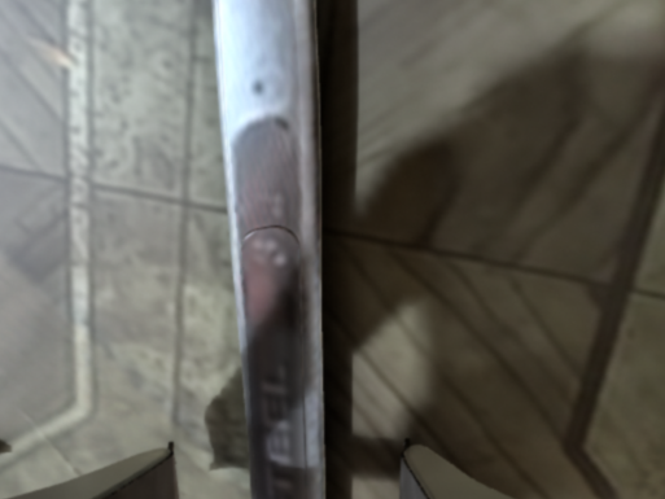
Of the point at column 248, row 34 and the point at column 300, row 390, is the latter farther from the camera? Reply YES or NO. YES
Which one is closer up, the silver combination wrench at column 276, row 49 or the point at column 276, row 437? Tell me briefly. The silver combination wrench at column 276, row 49, I think.
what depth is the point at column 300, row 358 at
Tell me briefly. It's about 149 mm away.
